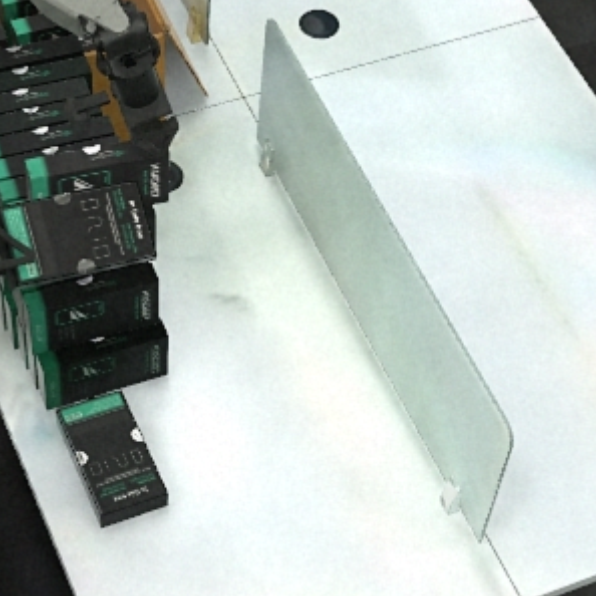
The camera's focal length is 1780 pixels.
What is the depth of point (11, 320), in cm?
274.9
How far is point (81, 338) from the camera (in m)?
2.686
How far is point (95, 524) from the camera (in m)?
2.642
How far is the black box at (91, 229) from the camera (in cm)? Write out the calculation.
Real size ≈ 17.1 cm
Endpoints: (24, 244), (146, 218)
Size in pixels = √((146 − 24)² + (244 − 218)²) = 125 px
Depth = focal length × real size / size in pixels = 1780 × 17.1 / 125 = 243.5 cm
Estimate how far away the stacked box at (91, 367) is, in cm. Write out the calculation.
Real size ≈ 20.6 cm
Endpoints: (38, 383), (168, 345)
Size in pixels = √((168 − 38)² + (383 − 345)²) = 135 px
Depth = focal length × real size / size in pixels = 1780 × 20.6 / 135 = 271.6 cm
